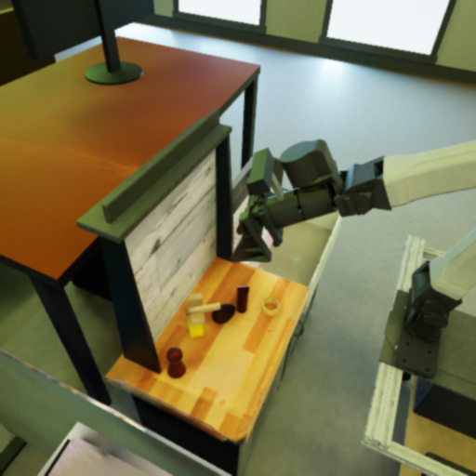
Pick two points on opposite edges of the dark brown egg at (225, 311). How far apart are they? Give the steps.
Physical size ≈ 5.6 cm
Edges: (213, 321), (234, 305)
Size in the image = √((234 - 213)² + (321 - 305)²) = 26 px
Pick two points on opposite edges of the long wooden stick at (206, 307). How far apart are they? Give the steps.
Physical size ≈ 7.1 cm
Edges: (185, 312), (220, 305)
Size in the image = √((220 - 185)² + (312 - 305)²) = 36 px
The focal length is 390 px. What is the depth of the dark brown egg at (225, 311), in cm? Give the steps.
Distance = focal length · physical size / size in the image = 390 · 5.6 / 26 = 84.0 cm
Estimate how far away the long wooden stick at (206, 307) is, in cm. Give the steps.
Distance = focal length · physical size / size in the image = 390 · 7.1 / 36 = 76.9 cm
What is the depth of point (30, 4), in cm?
104.2
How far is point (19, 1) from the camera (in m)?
1.014
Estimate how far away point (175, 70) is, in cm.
144.9
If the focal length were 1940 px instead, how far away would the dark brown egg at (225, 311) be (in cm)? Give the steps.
Distance = focal length · physical size / size in the image = 1940 · 5.6 / 26 = 417.8 cm
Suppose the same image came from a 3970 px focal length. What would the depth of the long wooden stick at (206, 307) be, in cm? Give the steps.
Distance = focal length · physical size / size in the image = 3970 · 7.1 / 36 = 783.0 cm
